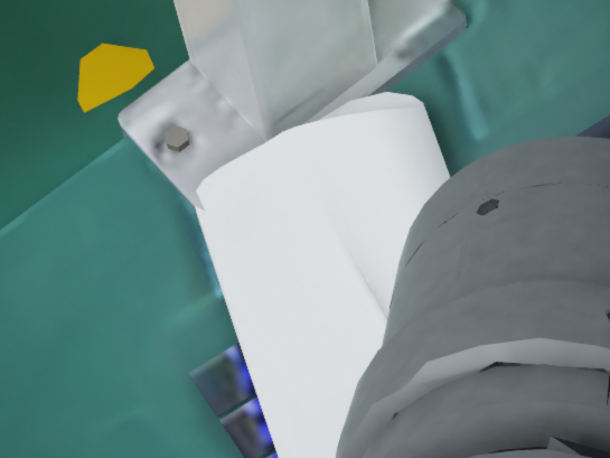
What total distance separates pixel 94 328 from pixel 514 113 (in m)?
0.15

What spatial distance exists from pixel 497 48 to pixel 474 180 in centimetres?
42.5

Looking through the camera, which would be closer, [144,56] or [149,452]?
[149,452]

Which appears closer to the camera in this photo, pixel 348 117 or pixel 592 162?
pixel 592 162

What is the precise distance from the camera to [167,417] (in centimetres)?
86.9

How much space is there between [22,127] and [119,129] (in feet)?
0.10

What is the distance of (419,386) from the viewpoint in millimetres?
442

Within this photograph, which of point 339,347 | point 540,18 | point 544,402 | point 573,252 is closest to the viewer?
point 544,402

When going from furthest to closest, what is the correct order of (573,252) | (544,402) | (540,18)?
(540,18) → (573,252) → (544,402)

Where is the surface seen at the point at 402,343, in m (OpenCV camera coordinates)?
(0.015, 0.018, 0.454)

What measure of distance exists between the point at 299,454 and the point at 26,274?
0.348ft

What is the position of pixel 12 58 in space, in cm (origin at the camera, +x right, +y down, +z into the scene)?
(-9.5, -5.5, 93.1)

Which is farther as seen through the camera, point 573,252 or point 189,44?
point 189,44

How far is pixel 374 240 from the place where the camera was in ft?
2.81

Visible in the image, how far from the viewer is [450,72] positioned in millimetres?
910

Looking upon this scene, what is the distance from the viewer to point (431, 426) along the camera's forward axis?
0.43 m

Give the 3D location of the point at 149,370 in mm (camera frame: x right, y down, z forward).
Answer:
(-48, 43, 876)

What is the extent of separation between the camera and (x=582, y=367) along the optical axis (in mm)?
435

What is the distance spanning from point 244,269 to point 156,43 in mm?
94

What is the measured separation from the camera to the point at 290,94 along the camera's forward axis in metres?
0.88

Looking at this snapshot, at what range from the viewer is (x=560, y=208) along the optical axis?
1.550ft

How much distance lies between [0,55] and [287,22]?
0.13 metres

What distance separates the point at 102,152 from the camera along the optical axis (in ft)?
3.00
